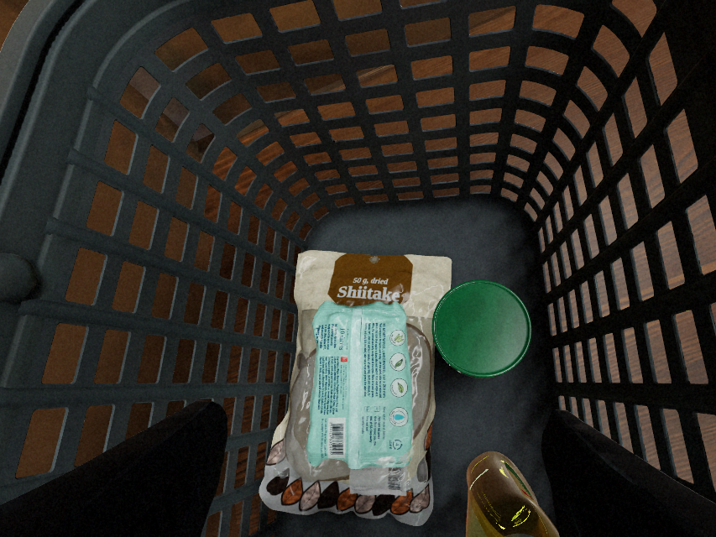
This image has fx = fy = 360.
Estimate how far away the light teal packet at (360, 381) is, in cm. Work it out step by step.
Physical span: about 12.5 cm
Edge pixels: (358, 469), (362, 305)
Span in the image = sqrt((362 - 358)^2 + (469 - 305)^2) = 164 px
Distance from the camera = focal length * physical span / span in the image = 360 * 12.5 / 164 = 27.4 cm
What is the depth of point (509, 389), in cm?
31.1
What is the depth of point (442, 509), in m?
0.296
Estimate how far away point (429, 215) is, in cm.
37.2
